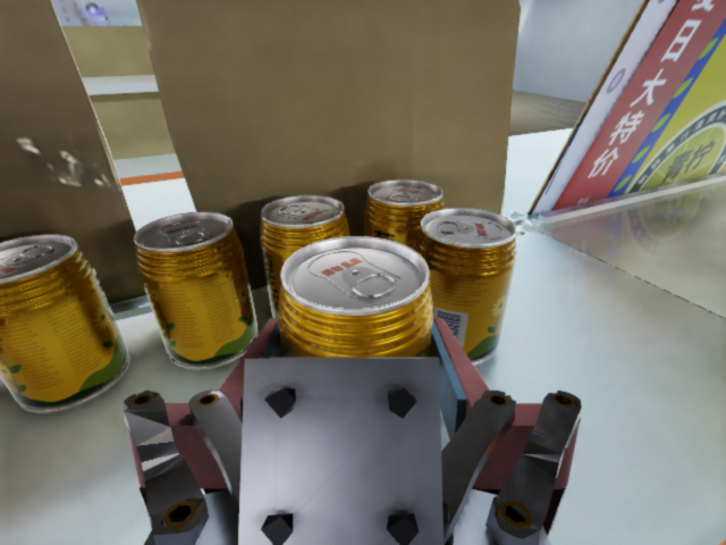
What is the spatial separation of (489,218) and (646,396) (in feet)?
0.474

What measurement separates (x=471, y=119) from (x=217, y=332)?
29.0cm

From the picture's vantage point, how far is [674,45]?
373mm

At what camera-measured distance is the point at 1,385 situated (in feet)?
0.835

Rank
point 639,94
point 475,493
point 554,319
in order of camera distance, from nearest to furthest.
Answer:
point 475,493 → point 554,319 → point 639,94

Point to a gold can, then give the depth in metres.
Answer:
(78, 359), 0.227 metres

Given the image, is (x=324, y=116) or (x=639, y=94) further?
(x=639, y=94)

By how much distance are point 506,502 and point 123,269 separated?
329mm

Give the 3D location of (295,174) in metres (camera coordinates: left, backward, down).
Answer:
(0.055, -0.317, -0.080)

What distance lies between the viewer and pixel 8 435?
8.71 inches

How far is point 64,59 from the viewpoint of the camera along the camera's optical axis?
229 mm

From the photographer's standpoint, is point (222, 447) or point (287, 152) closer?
point (222, 447)

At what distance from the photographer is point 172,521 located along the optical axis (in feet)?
0.248

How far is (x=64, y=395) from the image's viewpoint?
229 millimetres

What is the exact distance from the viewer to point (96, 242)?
294 millimetres

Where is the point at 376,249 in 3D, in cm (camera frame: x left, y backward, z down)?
(-0.6, -17.7, -1.1)

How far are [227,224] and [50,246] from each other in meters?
0.100

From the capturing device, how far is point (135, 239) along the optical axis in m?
0.232
